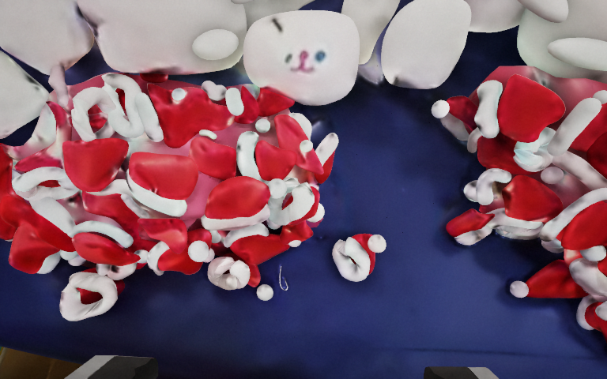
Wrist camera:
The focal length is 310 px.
<question>Compare the little hat at [243, 208] with the spot at pixel [38, 242]: which one is closer to the camera?</question>
<answer>The little hat at [243, 208]</answer>
<question>Compare the white plush animal at [333, 53] with the spot at pixel [427, 234]: which one is closer to the camera?</question>
<answer>The white plush animal at [333, 53]</answer>
<question>How far is the spot at pixel [115, 65] from me, looking through this camera?</question>
<answer>11.1 inches</answer>
